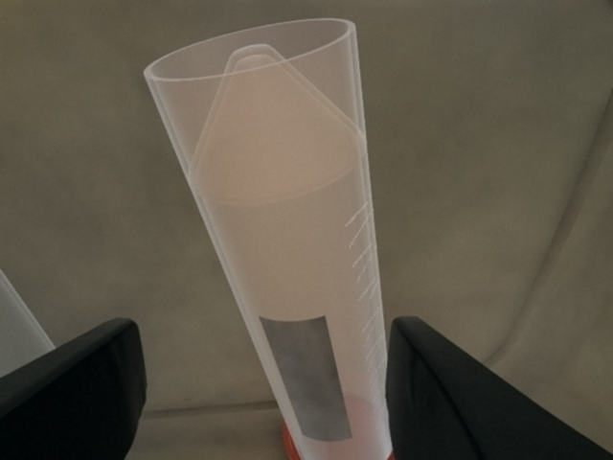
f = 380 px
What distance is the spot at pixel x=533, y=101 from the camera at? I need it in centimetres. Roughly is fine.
I'd say 7 cm.
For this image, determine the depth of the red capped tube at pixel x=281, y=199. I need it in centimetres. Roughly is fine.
It's roughly 5 cm from the lens.
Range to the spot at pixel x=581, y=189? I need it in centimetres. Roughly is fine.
Roughly 8 cm.
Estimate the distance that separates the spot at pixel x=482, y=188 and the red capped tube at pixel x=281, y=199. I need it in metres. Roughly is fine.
That's roughly 0.06 m.
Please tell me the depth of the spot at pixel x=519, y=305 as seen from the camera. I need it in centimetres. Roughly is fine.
Roughly 11 cm.
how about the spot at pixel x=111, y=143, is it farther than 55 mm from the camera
Yes
